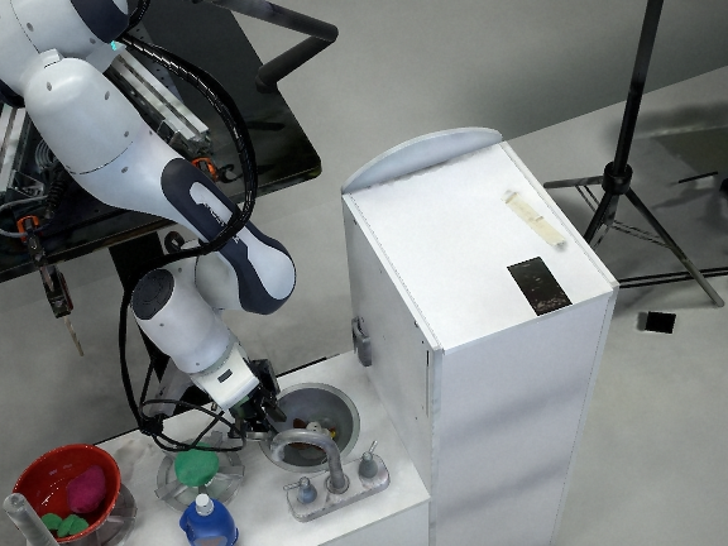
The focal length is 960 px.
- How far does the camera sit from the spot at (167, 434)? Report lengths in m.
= 1.54
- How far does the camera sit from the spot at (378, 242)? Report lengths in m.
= 1.27
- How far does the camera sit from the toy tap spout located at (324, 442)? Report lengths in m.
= 1.35
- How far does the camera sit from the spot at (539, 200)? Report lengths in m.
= 1.31
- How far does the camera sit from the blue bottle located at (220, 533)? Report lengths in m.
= 1.36
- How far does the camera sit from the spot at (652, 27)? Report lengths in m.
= 1.66
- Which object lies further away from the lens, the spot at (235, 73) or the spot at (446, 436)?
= spot at (235, 73)
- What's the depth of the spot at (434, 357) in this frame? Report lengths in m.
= 1.17
